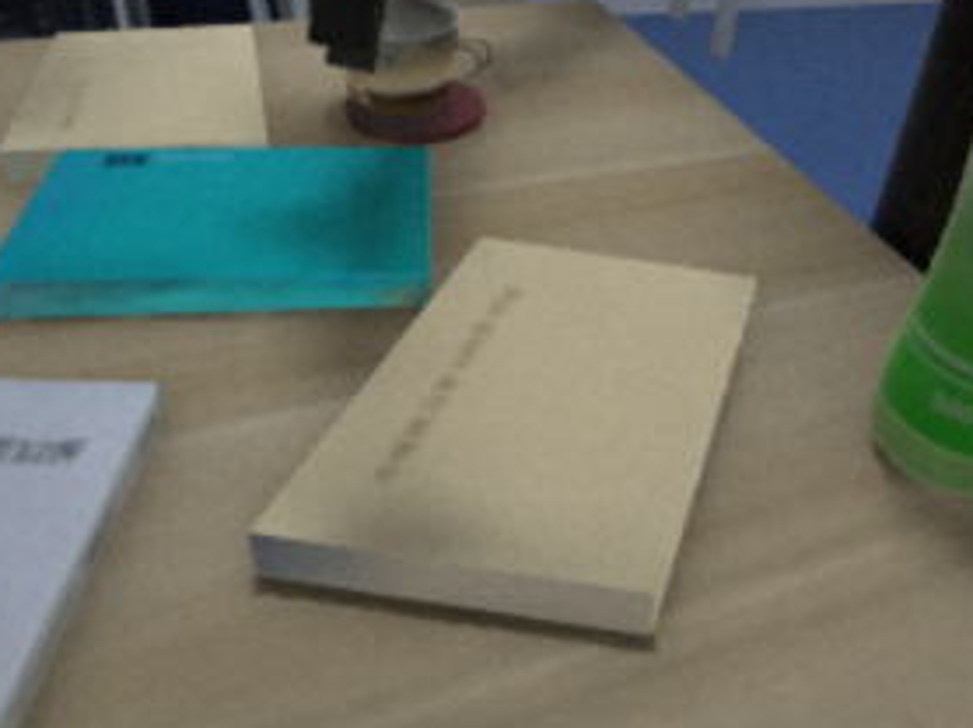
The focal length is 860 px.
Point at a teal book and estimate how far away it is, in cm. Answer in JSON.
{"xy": [253, 204], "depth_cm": 43.7}
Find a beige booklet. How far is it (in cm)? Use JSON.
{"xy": [551, 355], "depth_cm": 35.6}
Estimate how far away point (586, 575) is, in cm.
27.3
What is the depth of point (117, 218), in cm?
41.9
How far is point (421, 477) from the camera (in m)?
0.300
